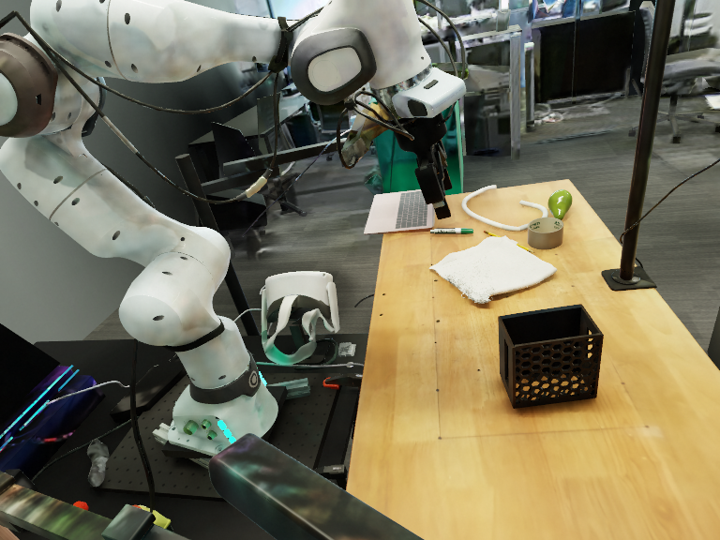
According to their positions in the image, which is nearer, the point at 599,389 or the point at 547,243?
the point at 599,389

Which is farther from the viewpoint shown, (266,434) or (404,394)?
(266,434)

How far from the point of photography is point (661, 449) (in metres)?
0.63

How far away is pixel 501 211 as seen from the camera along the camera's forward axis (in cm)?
135.3

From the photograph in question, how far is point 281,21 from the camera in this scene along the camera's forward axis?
25.51 inches

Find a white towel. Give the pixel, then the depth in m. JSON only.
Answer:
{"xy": [504, 259], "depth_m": 1.103}

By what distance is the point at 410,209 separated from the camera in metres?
1.46

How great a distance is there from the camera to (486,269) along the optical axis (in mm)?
1082

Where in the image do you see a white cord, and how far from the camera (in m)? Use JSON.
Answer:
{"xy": [467, 212], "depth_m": 1.367}

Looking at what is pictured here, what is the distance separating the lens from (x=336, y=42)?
54.7cm

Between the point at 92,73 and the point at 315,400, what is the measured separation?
27.91 inches

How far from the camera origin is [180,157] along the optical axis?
104.2 centimetres

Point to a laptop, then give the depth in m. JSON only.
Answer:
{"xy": [415, 208], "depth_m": 1.456}

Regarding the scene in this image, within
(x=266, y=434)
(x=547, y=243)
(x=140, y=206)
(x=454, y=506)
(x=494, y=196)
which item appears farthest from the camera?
(x=494, y=196)

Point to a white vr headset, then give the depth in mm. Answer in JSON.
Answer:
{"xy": [298, 291], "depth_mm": 1033}

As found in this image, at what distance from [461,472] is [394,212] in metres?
0.94

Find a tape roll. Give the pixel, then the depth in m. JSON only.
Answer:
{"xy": [542, 237], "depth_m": 1.111}

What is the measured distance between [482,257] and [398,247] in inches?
9.96

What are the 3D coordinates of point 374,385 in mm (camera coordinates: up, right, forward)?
(-218, 27, 842)

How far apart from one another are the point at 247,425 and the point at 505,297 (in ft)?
1.98

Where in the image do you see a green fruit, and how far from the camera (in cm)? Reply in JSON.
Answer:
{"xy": [562, 199], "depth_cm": 123.2}

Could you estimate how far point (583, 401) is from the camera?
72.5 centimetres

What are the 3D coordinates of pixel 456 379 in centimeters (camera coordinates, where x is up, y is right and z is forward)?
(-20.0, 17.6, 81.7)
